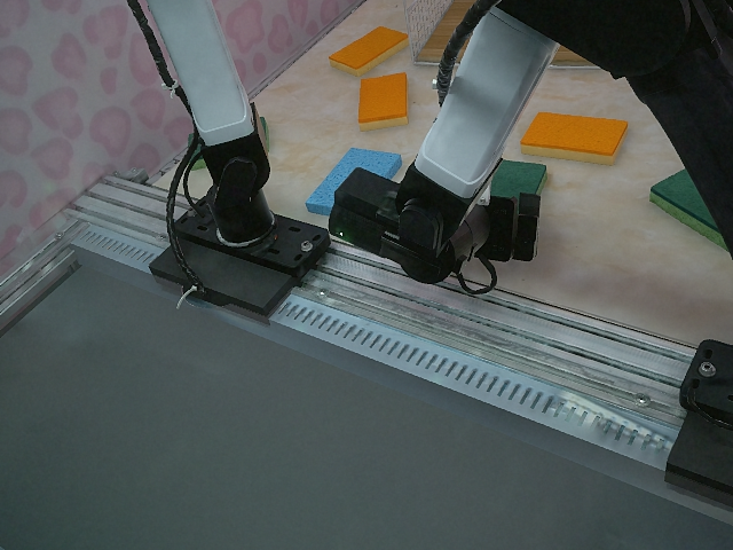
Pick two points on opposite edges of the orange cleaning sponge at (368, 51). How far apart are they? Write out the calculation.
True span ≈ 11.8 cm
Edge pixels: (339, 69), (401, 32)
Apparent span = sqrt((401 - 339)^2 + (69 - 32)^2) = 72 px
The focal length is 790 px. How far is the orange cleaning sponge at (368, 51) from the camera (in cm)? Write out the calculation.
Depth = focal length * true span / apparent span = 790 * 11.8 / 72 = 129.5 cm
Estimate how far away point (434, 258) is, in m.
0.674
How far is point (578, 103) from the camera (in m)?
1.033
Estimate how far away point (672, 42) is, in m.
0.436
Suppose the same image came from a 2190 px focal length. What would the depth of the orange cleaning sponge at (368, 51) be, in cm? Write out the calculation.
Depth = focal length * true span / apparent span = 2190 * 11.8 / 72 = 358.9 cm
